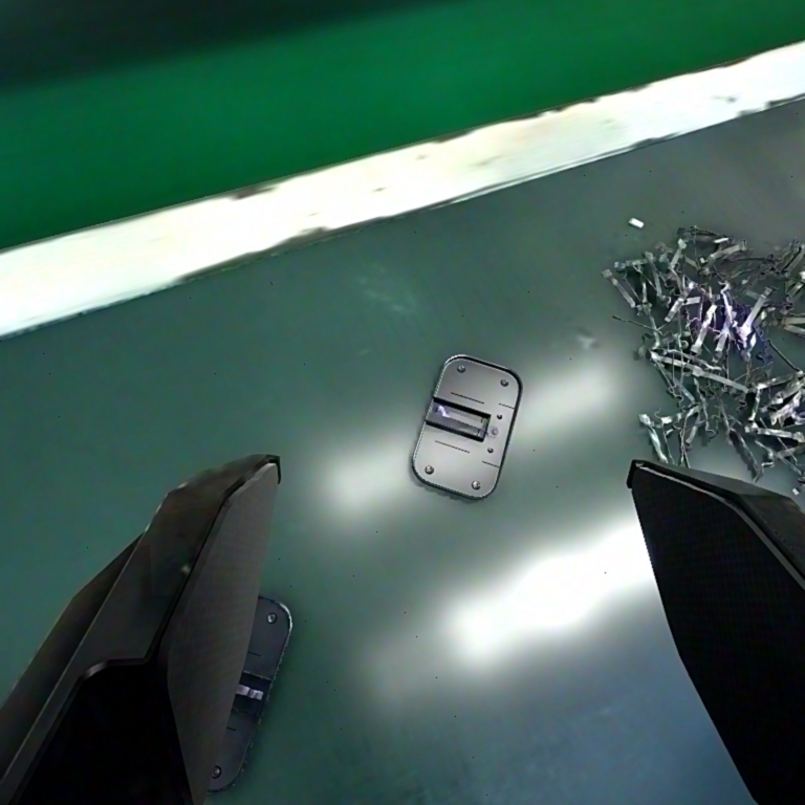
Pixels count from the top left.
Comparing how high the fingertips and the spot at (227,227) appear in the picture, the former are lower.
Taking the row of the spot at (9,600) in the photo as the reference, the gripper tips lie above it.
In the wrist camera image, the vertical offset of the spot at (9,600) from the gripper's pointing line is 11.7 centimeters down.
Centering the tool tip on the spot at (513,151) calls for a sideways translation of 5.2 centimeters right.
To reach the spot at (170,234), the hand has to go left.
